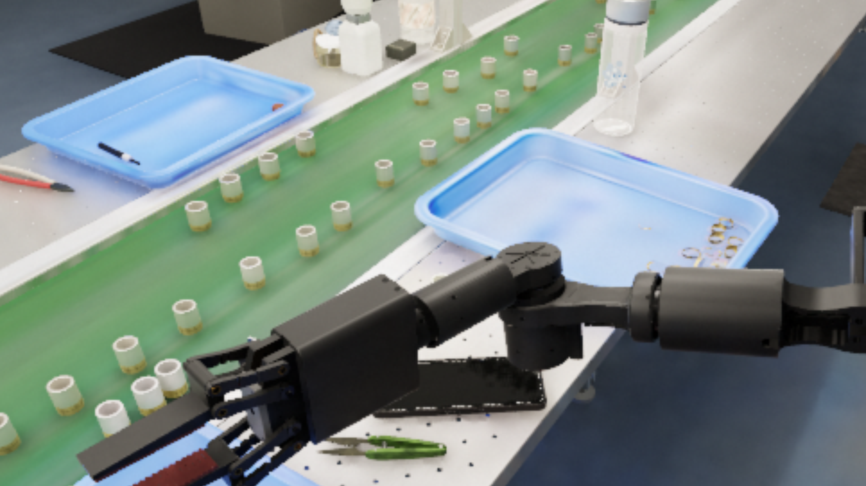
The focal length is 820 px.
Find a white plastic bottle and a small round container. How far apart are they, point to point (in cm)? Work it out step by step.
White plastic bottle: pixel (355, 54), depth ≈ 134.3 cm
Small round container: pixel (327, 47), depth ≈ 136.7 cm
Offset in the image plane ≈ 5.7 cm
Depth offset = 136.7 - 134.3 = 2.4 cm
Straight-line distance = √(offset in the image plane² + depth offset²) = √(5.7² + 2.4²) = 6.2 cm
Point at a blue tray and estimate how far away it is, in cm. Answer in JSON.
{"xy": [180, 126], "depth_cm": 119.4}
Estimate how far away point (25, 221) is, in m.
0.991
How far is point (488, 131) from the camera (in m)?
1.249
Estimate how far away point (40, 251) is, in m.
0.944
